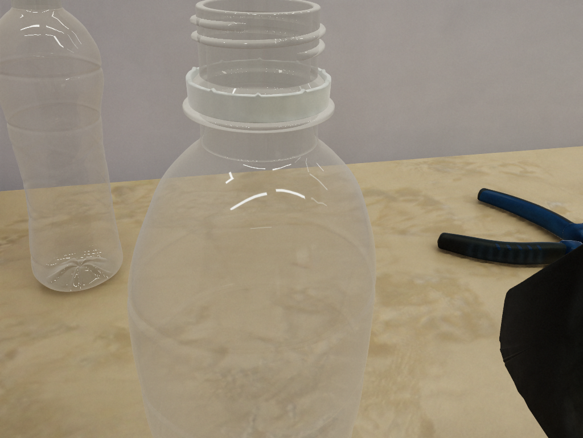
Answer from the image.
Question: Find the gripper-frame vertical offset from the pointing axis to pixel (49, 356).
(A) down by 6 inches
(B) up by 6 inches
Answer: A

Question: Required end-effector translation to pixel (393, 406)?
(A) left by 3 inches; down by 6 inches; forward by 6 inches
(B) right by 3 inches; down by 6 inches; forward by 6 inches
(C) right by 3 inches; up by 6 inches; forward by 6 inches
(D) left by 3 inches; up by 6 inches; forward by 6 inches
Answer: B

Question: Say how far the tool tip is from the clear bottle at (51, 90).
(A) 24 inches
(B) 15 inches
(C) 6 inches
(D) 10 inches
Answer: D

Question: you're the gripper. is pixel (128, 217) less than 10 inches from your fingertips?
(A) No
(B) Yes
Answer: A

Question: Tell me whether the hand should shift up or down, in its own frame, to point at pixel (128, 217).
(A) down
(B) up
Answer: A

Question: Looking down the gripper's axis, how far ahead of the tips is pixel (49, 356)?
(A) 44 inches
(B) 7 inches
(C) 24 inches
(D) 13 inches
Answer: B

